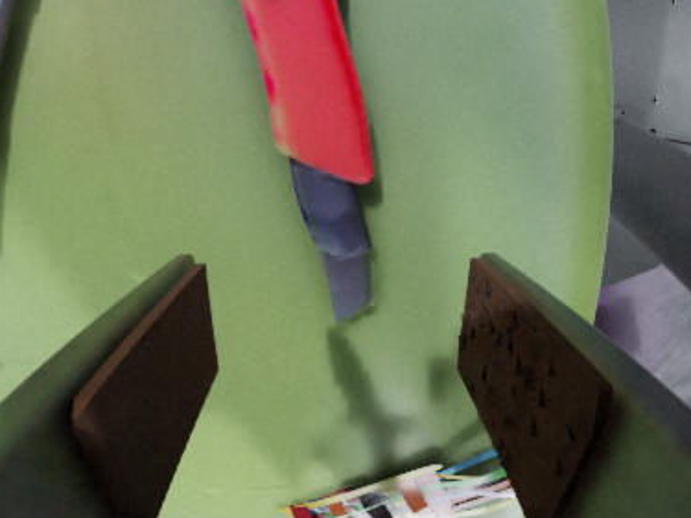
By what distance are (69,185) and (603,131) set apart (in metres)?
0.223

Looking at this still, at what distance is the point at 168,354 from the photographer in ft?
0.192

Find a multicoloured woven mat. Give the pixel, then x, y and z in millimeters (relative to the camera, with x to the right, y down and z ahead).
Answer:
[376,515], at (27, 206, 300)

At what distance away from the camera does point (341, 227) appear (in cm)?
15.5

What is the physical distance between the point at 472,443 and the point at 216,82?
0.266m

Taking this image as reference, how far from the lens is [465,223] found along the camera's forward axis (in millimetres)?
172

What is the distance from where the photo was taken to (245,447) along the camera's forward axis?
23.9cm

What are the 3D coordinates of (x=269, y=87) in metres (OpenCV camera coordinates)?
(-0.022, -0.052, 0.119)

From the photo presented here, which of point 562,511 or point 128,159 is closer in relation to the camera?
point 562,511

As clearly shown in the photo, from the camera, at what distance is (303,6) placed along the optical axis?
0.351 ft

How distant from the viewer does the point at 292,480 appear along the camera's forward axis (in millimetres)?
267

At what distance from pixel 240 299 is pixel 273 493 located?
0.597 feet

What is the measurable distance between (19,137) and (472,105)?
172 mm

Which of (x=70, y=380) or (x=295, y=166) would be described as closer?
(x=70, y=380)

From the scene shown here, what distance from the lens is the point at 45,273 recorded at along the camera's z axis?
15.8 cm

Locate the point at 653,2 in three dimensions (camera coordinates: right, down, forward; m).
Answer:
(0.488, -0.416, 0.468)

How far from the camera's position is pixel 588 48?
0.137 meters

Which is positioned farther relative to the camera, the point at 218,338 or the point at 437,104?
the point at 218,338
